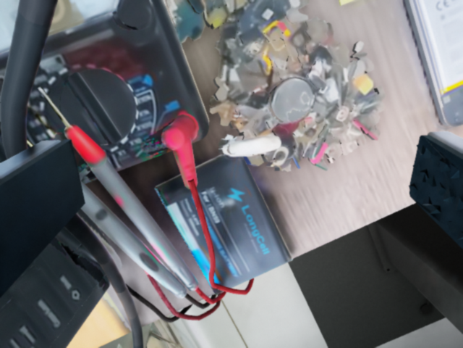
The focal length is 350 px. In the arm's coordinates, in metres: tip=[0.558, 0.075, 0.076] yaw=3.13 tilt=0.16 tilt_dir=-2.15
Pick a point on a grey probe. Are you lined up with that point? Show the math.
Grey probe: at (168, 254)
Going straight down, the gripper lands at: (225, 122)
Gap right in the image ~ -0.039 m
Gap up in the image ~ -0.080 m
Image right, in the arm's axes = (cos(yaw), sin(yaw)) = (cos(3.13), sin(3.13)) = (-1.000, 0.012)
Image up, in the arm's axes = (-sin(yaw), cos(yaw)) = (-0.012, -1.000)
Move = gap right * image right + gap up * image up = -0.039 * (-1.000, 0.012) + (-0.080) * (-0.012, -1.000) = (0.040, 0.080) m
New position = tip + move = (0.558, 0.075) + (0.040, 0.080) = (0.598, 0.155) m
Distance to move = sqrt(0.040**2 + 0.080**2) = 0.089 m
Lined up (within 0.02 m)? 0.089 >= 0.02, so no
